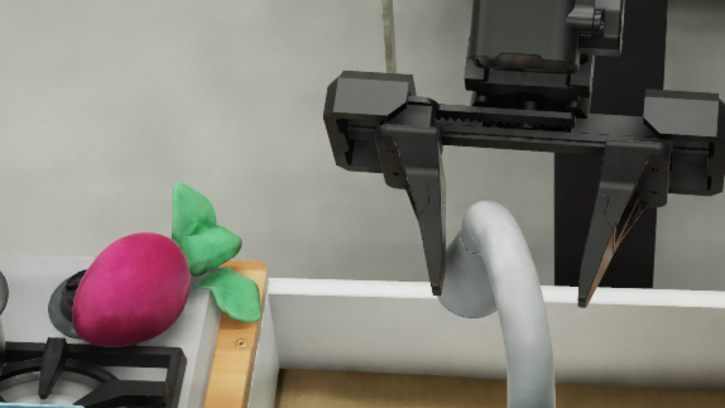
- Looking at this photo, what's the depth of the grey faucet spout at 503,281?
- The grey faucet spout at 503,281 sits 0.843 metres from the camera.
- Say the depth of the pink radish at 149,291.
- The camera sees the pink radish at 149,291 at a depth of 1.063 metres.
- Would you say the point at 466,119 lies more than 2 metres from where the camera is?
- no
- How far is the point at 709,248 from where the picture was taken?
- Relative to the camera, the point at 709,248 sits at a depth of 1.882 metres.
- which is nearer, the point at 264,274 or the point at 260,166
- In the comparison between the point at 264,274 and the point at 260,166, the closer to the camera is the point at 264,274.
- Tell me which of the point at 131,80 and the point at 260,325 is more distant from the lens.
- In terms of distance to the camera, between the point at 131,80 and the point at 260,325 the larger belongs to the point at 131,80.
- Camera-to-point at 219,111 range?
- In this image, the depth of the point at 219,111 is roughly 2.055 metres.
